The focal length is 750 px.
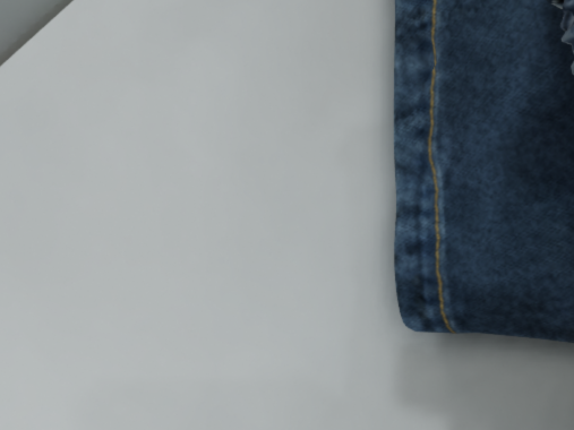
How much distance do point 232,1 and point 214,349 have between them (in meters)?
0.131

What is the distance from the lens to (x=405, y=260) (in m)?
0.253

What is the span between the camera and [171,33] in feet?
0.980

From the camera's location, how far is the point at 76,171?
1.029ft

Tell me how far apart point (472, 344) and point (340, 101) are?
0.096 m

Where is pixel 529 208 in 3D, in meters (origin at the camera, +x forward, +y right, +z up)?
(0.240, 0.074, 0.001)

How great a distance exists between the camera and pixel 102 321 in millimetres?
308

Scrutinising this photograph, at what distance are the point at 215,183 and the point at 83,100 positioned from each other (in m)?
0.071

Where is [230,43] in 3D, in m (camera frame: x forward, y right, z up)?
(0.290, -0.022, 0.063)

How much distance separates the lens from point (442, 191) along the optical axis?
252mm

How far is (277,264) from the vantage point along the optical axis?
28.1cm

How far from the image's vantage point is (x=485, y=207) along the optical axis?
245 mm

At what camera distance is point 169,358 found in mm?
297

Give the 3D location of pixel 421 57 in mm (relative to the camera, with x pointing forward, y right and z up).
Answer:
(256, 43, 50)

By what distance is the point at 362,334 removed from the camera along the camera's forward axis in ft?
0.883
